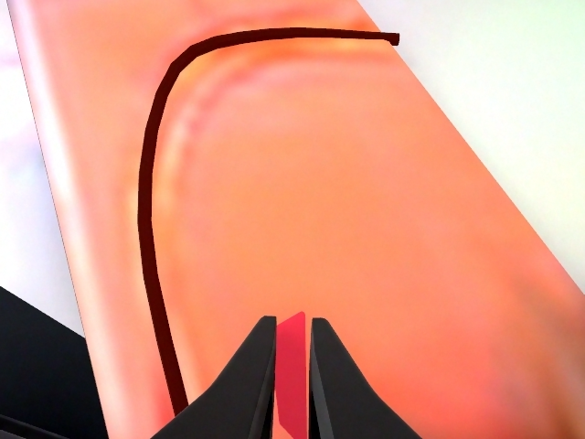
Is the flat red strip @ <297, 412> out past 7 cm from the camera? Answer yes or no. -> Yes.
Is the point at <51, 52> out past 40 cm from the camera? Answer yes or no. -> No.
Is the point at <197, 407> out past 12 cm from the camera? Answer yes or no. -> No.
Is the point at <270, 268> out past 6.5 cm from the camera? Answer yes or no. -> Yes.
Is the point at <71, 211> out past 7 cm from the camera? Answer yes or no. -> Yes.
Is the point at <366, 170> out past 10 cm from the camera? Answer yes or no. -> Yes.
